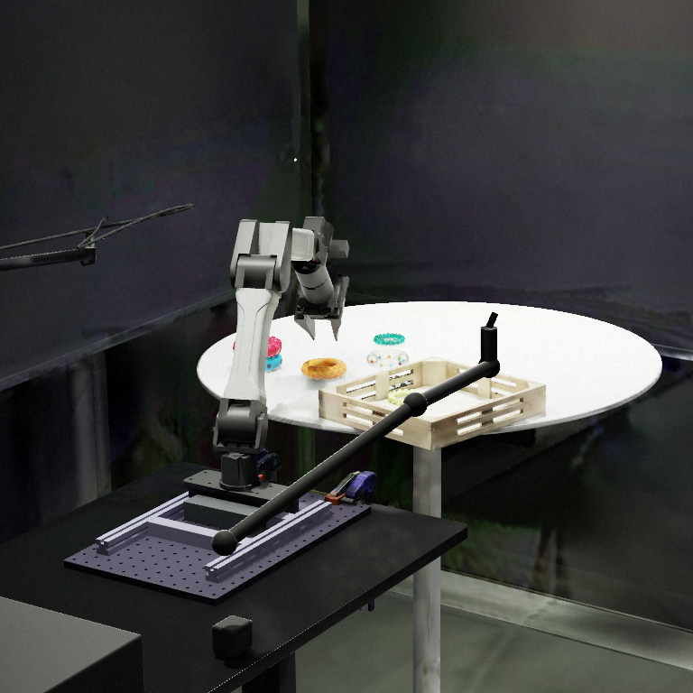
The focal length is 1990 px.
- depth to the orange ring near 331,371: 3.8 m
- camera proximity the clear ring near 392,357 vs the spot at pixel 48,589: the spot at pixel 48,589
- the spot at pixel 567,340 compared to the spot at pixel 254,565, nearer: the spot at pixel 254,565
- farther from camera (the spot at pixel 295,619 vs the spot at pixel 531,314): the spot at pixel 531,314
